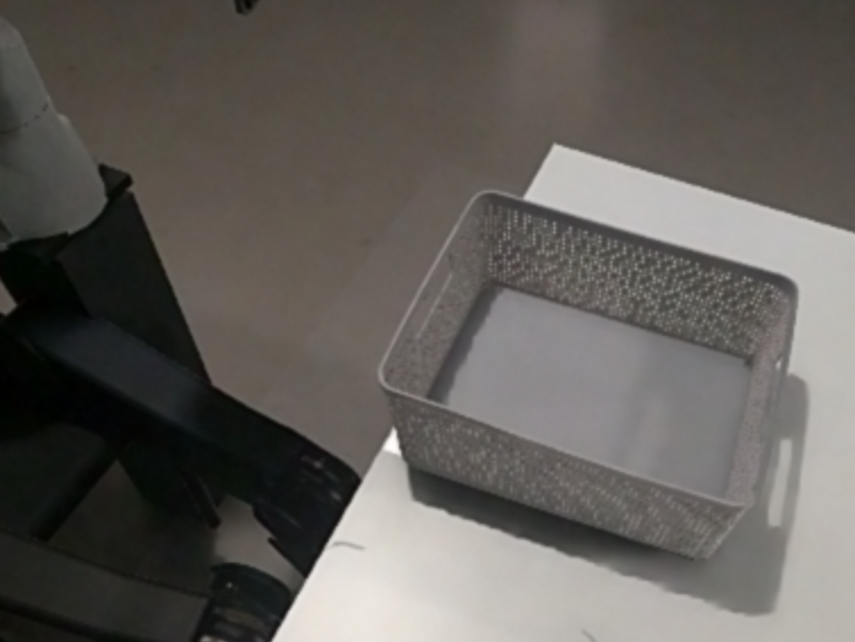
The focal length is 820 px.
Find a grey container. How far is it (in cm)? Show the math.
Position in the image: (549, 386)
Opposite edges: (546, 510), (630, 229)
Apparent span = √((630 - 546)² + (510 - 229)²) = 293 px
True span ≈ 29.9 cm
Distance from the camera = focal length × true span / apparent span = 820 × 29.9 / 293 = 83.7 cm
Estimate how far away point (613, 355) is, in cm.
89.6
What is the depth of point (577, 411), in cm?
84.9
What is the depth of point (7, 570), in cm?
91.2
